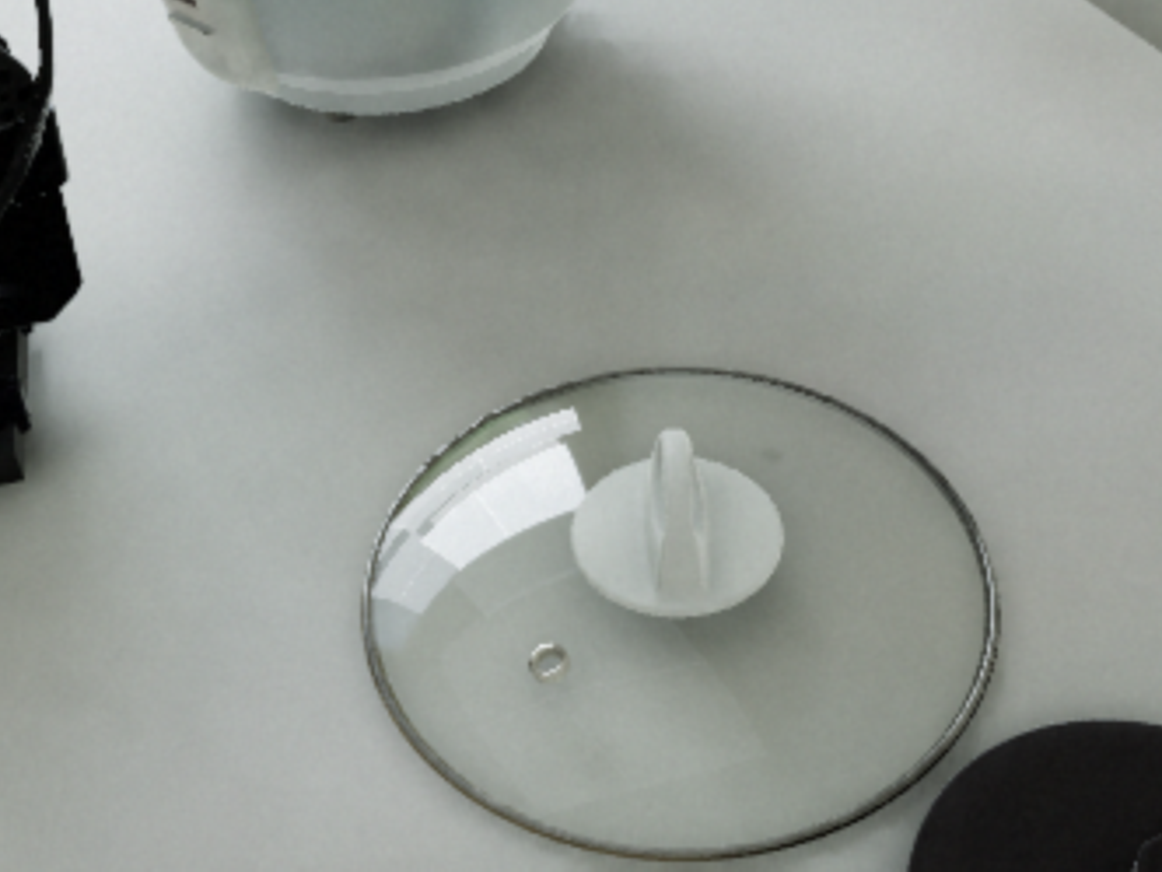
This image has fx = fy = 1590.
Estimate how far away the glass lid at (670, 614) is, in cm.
47.9
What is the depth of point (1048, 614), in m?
0.480
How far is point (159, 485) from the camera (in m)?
0.538
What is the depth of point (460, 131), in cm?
71.2
